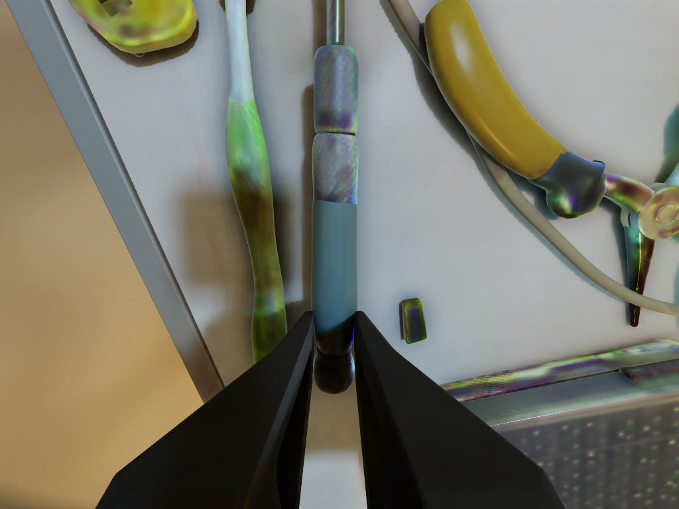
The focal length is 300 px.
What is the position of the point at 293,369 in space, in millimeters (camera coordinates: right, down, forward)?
(-11, 26, 68)

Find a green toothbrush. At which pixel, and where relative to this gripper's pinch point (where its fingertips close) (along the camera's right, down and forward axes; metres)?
[241, 127], offset (-0.031, -0.069, -0.016)

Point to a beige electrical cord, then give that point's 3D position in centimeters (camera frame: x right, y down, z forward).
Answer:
(524, 204), at (7.3, -2.0, 11.6)

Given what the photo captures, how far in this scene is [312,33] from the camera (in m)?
0.101

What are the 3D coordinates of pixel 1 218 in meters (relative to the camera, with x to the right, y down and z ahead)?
(-0.978, -0.105, 0.855)

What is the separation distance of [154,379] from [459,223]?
124.4 centimetres

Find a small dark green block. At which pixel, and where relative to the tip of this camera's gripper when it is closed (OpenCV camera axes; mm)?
(414, 305), offset (34, -5, 13)

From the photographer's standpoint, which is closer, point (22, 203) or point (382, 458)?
point (382, 458)

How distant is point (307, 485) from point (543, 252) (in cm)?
17.7

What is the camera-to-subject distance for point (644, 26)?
103mm

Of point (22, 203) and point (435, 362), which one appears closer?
point (435, 362)

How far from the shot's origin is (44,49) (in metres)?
0.099

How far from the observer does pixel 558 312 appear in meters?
0.138

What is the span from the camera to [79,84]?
10.2 cm

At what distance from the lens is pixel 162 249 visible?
12.4 cm

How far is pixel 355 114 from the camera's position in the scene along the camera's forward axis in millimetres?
87

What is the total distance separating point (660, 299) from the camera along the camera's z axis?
0.137 meters

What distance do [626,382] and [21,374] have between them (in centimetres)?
156.1

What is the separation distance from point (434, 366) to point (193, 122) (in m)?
0.150

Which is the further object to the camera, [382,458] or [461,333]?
[461,333]
